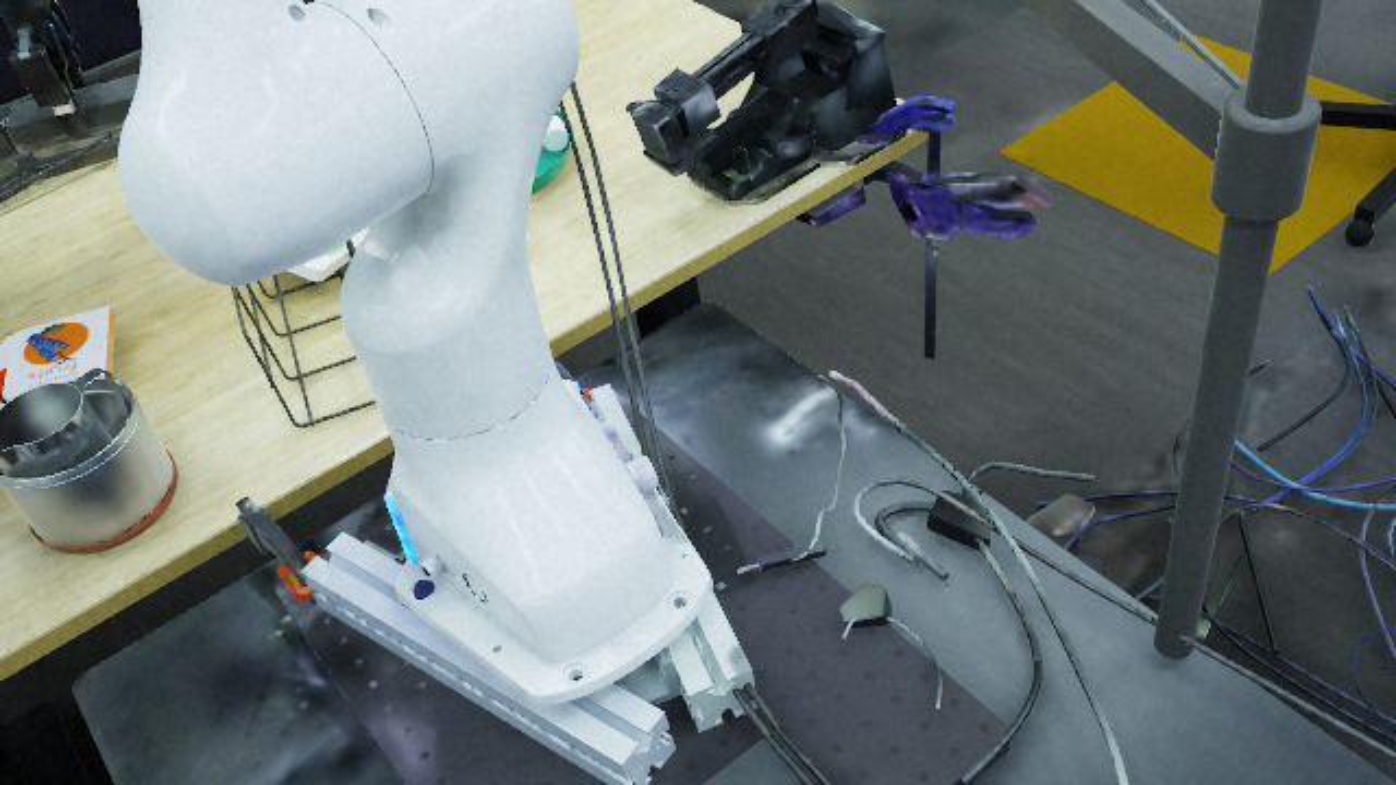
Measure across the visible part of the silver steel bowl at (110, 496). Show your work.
Physical span ≈ 11.6 cm
Edges: (32, 531), (157, 435)
Span in the image = √((157 - 32)² + (531 - 435)²) = 158 px
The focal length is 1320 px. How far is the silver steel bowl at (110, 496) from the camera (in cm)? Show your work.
Distance from the camera = focal length × physical span / span in the image = 1320 × 11.6 / 158 = 96.9 cm
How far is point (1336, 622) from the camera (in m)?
1.698
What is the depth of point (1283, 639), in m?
1.690
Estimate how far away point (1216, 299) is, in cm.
63.4
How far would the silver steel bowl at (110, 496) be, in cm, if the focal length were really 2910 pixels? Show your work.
Distance from the camera = focal length × physical span / span in the image = 2910 × 11.6 / 158 = 213.6 cm
